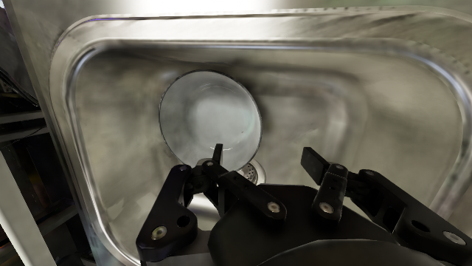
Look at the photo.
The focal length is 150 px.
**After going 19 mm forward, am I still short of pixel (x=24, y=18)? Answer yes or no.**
Yes

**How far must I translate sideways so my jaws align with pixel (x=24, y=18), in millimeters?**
Left by 259 mm

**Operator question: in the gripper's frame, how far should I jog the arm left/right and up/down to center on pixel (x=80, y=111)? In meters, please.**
Left by 0.235 m, up by 0.036 m

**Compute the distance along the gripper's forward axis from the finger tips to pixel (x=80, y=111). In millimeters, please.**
About 44 mm

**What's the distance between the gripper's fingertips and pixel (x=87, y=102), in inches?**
About 9.5 in

